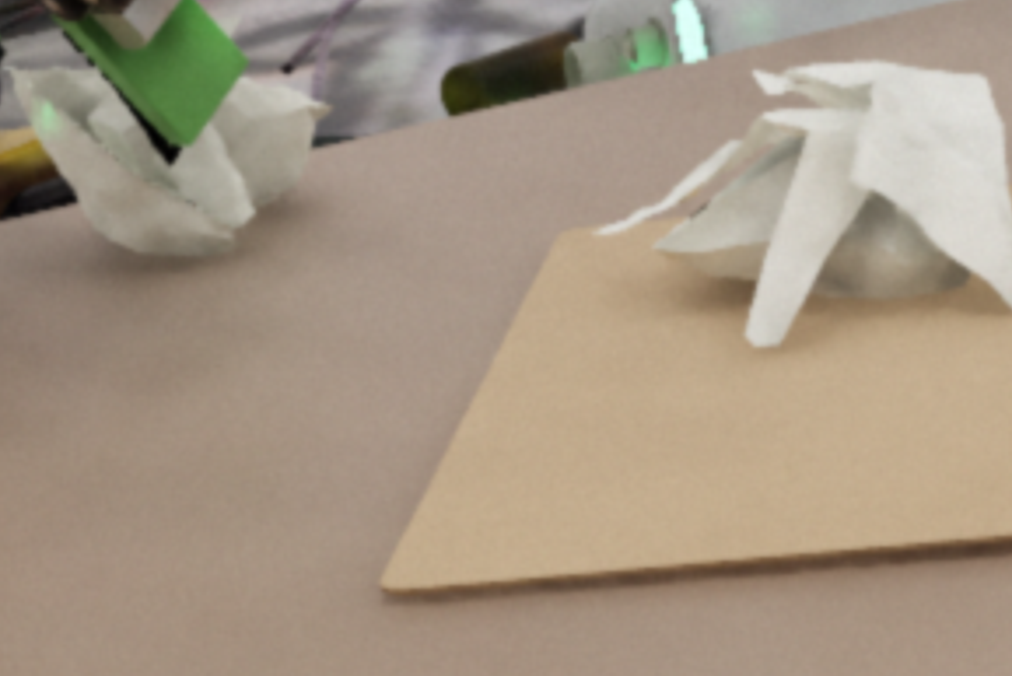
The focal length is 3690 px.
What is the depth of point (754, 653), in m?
0.511
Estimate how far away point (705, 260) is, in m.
0.680
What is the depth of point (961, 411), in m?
0.598
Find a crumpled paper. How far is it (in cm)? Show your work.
Position in the image: (845, 180)
Edges: (595, 231), (1004, 174)
Apparent span = sqrt((1004 - 595)**2 + (231 - 174)**2) = 413 px
Physical span ~ 7.6 cm
Depth = focal length * physical span / apparent span = 3690 * 7.6 / 413 = 67.9 cm
